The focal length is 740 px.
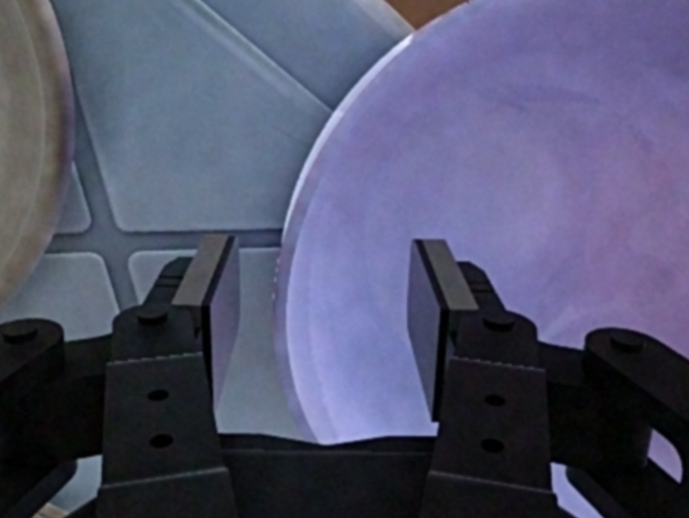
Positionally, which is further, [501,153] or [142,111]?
[501,153]

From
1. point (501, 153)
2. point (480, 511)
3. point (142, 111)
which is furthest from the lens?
point (501, 153)

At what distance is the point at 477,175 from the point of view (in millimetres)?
227

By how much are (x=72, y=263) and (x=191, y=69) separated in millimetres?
65

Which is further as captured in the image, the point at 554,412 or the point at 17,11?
the point at 17,11

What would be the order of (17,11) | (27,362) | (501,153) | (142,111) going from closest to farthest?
(27,362), (17,11), (142,111), (501,153)

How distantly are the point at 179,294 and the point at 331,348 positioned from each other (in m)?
0.089

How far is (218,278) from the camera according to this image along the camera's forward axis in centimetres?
13.4

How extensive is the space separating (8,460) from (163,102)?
11.5 centimetres

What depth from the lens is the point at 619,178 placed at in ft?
0.762

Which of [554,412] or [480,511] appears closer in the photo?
[480,511]

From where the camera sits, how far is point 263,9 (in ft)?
0.652

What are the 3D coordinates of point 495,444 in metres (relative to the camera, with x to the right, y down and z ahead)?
(0.016, 0.020, 0.082)

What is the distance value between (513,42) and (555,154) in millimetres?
45

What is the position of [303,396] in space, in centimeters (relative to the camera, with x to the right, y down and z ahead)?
(-1.0, 3.2, 17.4)

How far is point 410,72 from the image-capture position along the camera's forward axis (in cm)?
19.4

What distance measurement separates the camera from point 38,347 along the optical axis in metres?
0.107

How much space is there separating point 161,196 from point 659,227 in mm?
152

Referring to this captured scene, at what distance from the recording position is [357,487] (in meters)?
0.083

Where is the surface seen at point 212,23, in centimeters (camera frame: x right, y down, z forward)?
(-3.6, -6.3, 19.6)

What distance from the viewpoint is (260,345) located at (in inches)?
9.34

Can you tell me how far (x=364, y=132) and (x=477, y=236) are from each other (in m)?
0.056

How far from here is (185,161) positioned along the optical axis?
20.9 cm
